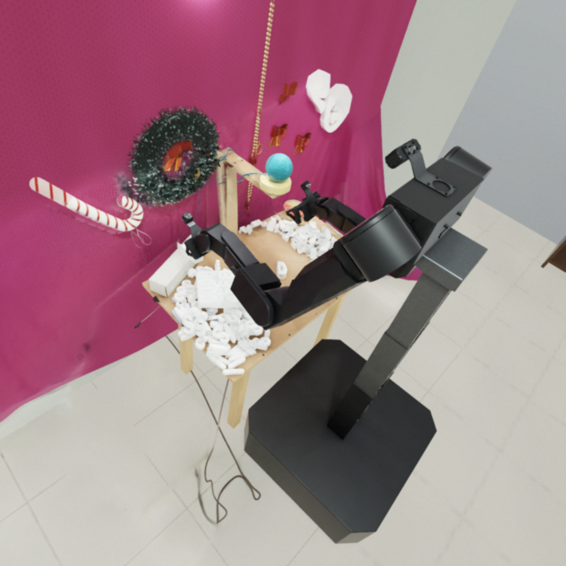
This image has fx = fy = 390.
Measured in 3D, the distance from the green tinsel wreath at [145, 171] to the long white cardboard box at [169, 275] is 0.35 meters.
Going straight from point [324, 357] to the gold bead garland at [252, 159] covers 0.90 meters.
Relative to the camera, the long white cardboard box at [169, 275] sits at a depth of 1.34 meters.
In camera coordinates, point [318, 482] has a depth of 1.41 meters.
